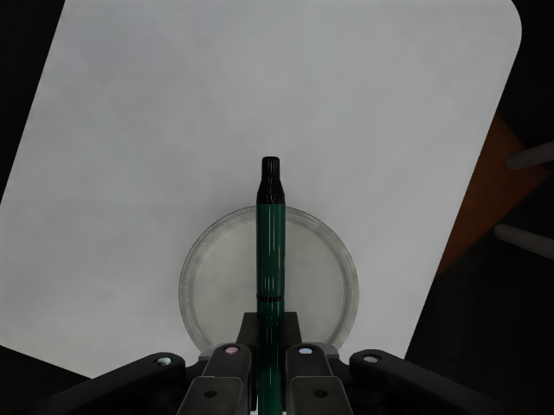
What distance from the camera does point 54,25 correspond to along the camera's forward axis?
896mm

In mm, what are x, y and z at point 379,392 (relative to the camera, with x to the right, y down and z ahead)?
(28, 50, 100)

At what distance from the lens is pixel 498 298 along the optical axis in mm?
974

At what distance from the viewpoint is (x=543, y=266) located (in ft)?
3.189

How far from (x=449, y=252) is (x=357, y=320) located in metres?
0.757

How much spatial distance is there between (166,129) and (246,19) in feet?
0.358

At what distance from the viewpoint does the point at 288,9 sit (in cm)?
29.6

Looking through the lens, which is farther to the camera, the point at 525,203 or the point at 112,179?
the point at 525,203

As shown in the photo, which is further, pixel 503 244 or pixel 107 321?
pixel 503 244

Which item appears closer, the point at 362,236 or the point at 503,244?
the point at 362,236

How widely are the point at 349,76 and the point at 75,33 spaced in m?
0.222

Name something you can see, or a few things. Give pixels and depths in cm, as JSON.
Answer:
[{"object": "dark green pen", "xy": [271, 195], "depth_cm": 13.8}]

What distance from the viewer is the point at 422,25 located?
0.979ft

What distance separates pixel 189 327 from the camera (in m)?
0.201

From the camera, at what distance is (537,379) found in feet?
3.256

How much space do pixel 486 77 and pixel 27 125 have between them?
0.374 metres

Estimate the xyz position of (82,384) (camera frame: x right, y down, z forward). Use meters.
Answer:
(-0.048, 0.044, 0.092)

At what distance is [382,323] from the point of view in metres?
0.310
